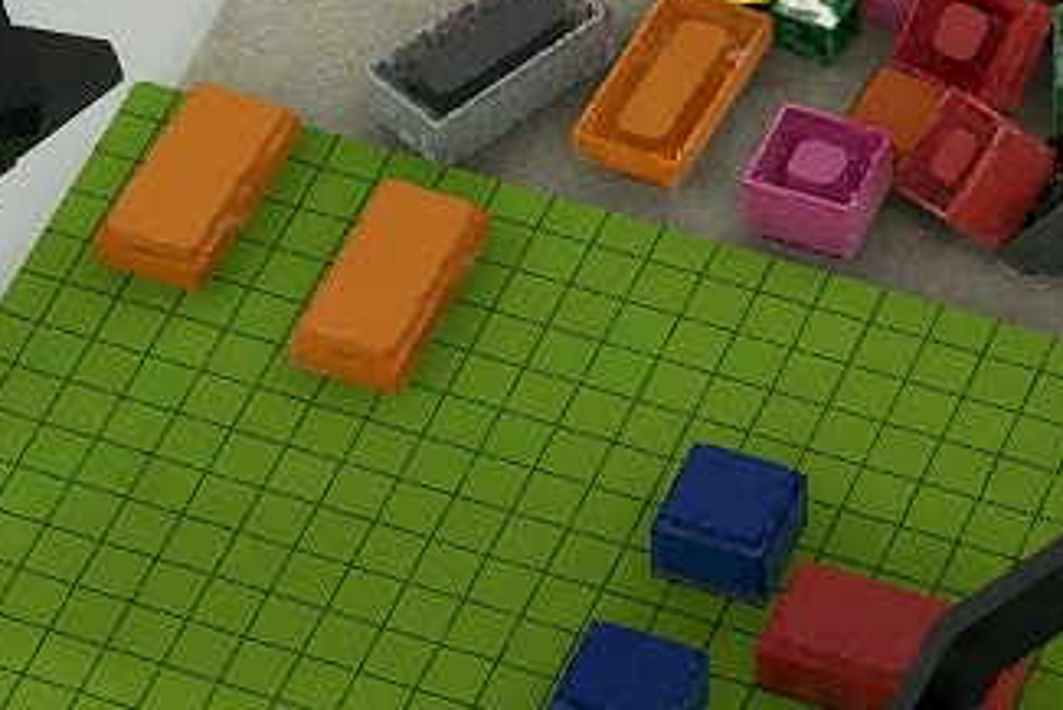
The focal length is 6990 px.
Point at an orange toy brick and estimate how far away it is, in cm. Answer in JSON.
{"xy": [672, 80], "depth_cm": 193.9}
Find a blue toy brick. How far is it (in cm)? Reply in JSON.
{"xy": [704, 538], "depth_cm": 180.3}
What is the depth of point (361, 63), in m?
1.97
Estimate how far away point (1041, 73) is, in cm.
195.3
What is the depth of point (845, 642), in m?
1.78
